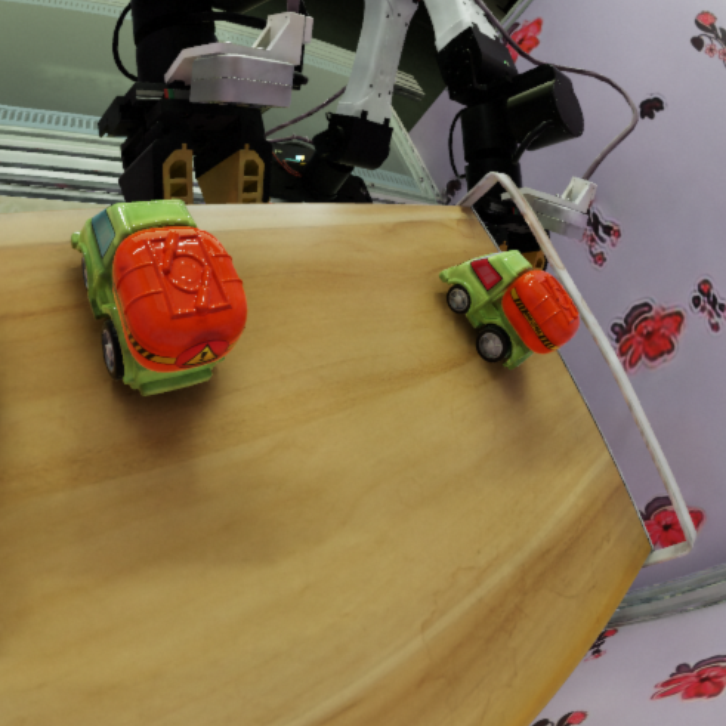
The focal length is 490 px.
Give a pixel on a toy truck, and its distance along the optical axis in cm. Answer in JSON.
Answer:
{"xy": [182, 309], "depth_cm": 8.5}

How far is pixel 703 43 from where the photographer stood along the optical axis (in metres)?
0.479

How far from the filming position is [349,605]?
11.5 cm

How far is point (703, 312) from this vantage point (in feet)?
1.836

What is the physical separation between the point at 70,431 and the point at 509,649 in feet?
0.459

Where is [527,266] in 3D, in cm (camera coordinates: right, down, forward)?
(6.3, -3.5, 17.9)

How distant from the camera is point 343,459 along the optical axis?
0.134 metres

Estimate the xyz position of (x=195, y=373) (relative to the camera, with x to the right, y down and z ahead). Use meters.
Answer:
(-0.039, 0.003, 0.110)

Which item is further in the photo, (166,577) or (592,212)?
(592,212)

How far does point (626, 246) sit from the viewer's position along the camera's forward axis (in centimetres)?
64.3

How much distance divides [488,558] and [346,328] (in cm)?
8.7

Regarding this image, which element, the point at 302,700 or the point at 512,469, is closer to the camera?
the point at 302,700

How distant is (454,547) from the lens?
0.141 meters

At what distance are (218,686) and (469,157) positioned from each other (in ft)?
1.566

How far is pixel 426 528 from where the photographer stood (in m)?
0.139

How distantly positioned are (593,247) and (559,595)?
2.142 ft

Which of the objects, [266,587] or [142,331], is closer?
[142,331]

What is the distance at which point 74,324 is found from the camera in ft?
0.345
